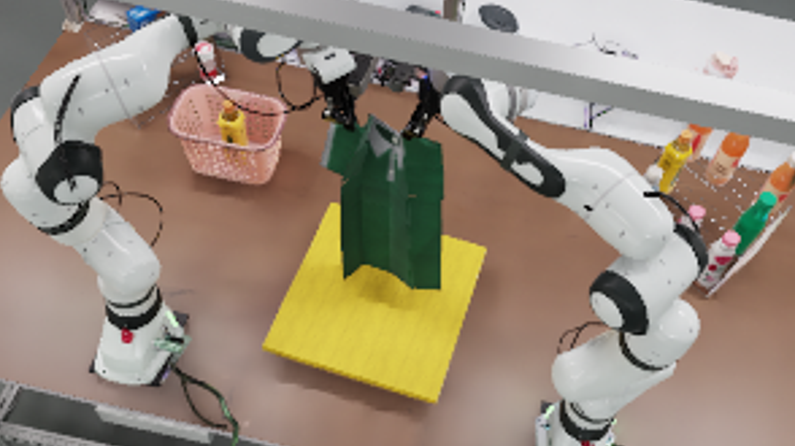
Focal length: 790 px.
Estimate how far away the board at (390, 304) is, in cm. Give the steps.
Physical size ≈ 42.0 cm
Edges: (297, 274), (459, 327)
Size in the image = √((459 - 297)² + (327 - 274)²) = 170 px
Depth = focal length · physical size / size in the image = 790 · 42.0 / 170 = 195.2 cm
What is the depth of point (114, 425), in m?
2.524
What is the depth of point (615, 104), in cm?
77.0
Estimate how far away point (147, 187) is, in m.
2.144
